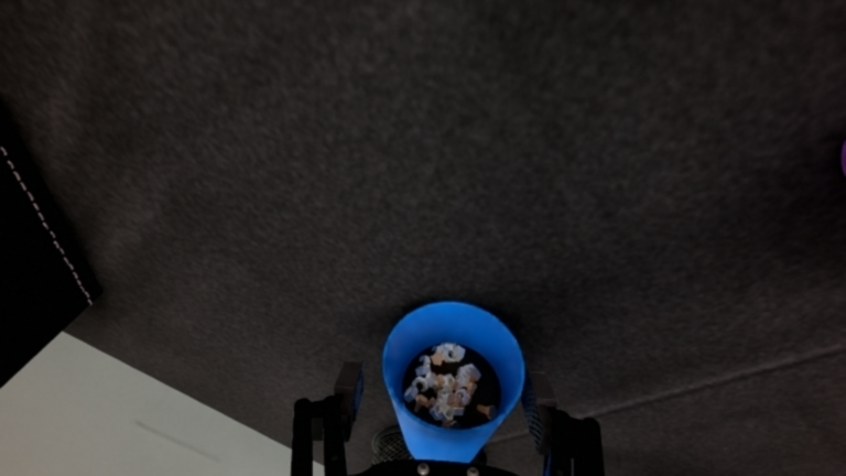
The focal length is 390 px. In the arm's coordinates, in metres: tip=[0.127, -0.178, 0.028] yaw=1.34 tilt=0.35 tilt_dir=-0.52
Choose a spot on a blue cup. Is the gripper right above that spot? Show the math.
Blue cup: at (466, 328)
Going straight down, the gripper lands at: (449, 325)
Offset right in the picture ≈ 0.008 m
Offset up in the picture ≈ -0.001 m
Picture right, in the arm's axes = (cos(yaw), sin(yaw)) = (cos(1.34), sin(1.34)) = (0.229, 0.973)
Picture up, in the arm's axes = (-sin(yaw), cos(yaw)) = (-0.973, 0.229)
Move = offset right * picture right + offset up * picture up = 0.008 * (0.229, 0.973) + (-0.001) * (-0.973, 0.229) = (0.003, 0.008) m
New position = tip + move = (0.127, -0.178) + (0.003, 0.008) = (0.130, -0.170) m
Length of the move = sqrt(0.003^2 + 0.008^2) = 0.009 m
Lined up (within 0.02 m)? 0.009 < 0.02, so yes
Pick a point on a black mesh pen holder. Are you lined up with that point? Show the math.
Black mesh pen holder: at (394, 431)
Going straight down, the gripper lands at: (449, 325)
Offset right in the picture ≈ -0.031 m
Offset up in the picture ≈ -0.123 m
Picture right, in the arm's axes = (cos(yaw), sin(yaw)) = (cos(1.34), sin(1.34)) = (0.229, 0.973)
Picture up, in the arm's axes = (-sin(yaw), cos(yaw)) = (-0.973, 0.229)
Move = offset right * picture right + offset up * picture up = -0.031 * (0.229, 0.973) + (-0.123) * (-0.973, 0.229) = (0.113, -0.058) m
New position = tip + move = (0.127, -0.178) + (0.113, -0.058) = (0.240, -0.236) m
Length of the move = sqrt(0.113^2 + (-0.058)^2) = 0.127 m
Lined up (within 0.02 m)? 0.127 >= 0.02, so no
